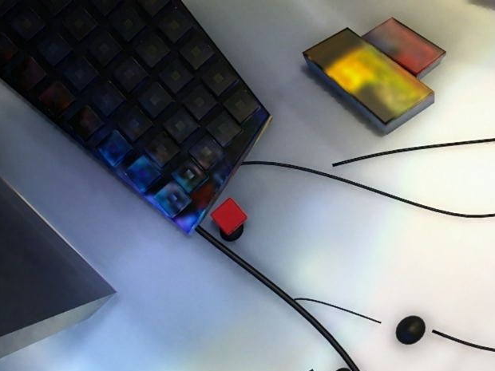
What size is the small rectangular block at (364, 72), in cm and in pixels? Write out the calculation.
Actual size: about 6.0 cm
Opposite edges: (326, 39), (414, 116)
Size in the image = sqrt((414 - 326)^2 + (116 - 39)^2) = 117 px
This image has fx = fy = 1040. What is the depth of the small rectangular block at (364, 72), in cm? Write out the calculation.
Depth = focal length * actual size / size in the image = 1040 * 6.0 / 117 = 53.3 cm
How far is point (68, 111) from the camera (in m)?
0.545
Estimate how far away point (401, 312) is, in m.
0.541
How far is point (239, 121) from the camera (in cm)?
53.1
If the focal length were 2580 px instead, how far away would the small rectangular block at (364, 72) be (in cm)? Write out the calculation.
Depth = focal length * actual size / size in the image = 2580 * 6.0 / 117 = 132.3 cm
